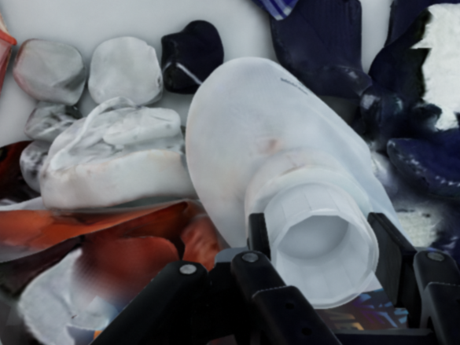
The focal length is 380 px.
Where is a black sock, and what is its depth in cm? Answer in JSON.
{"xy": [190, 45], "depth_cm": 41.1}
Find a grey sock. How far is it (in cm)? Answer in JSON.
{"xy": [49, 71], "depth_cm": 42.3}
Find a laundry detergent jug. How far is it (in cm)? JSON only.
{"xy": [273, 138], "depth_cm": 20.2}
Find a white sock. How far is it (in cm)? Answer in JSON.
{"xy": [141, 78], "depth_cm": 41.6}
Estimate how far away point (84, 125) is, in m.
0.36
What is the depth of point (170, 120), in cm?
34.7
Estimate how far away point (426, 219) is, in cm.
39.5
